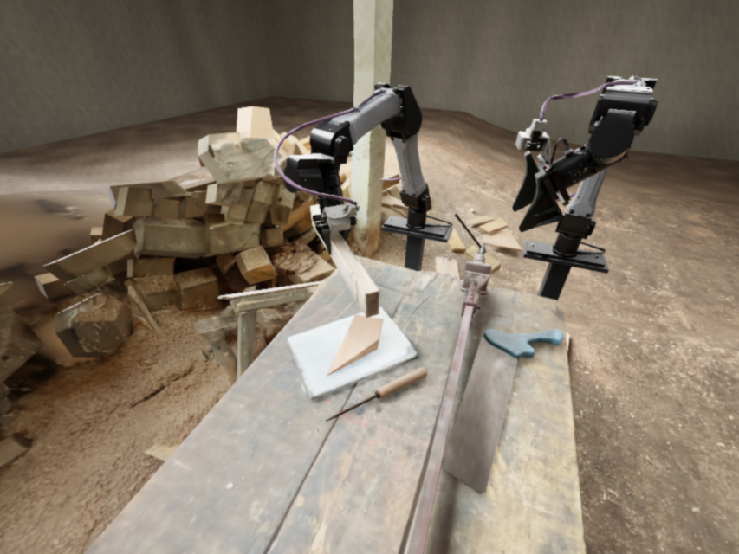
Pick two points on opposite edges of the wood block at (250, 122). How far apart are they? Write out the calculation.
True size ≈ 10.6 cm
Opposite edges: (237, 122), (271, 122)
Size in pixels = 271 − 237 = 34 px
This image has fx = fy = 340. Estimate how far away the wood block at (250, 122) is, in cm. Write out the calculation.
Depth = focal length × true size / size in pixels = 340 × 10.6 / 34 = 106.0 cm
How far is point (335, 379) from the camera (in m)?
0.659
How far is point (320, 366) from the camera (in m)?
0.684
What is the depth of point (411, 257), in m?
1.219
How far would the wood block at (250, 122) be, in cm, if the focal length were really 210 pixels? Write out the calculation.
Depth = focal length × true size / size in pixels = 210 × 10.6 / 34 = 65.5 cm
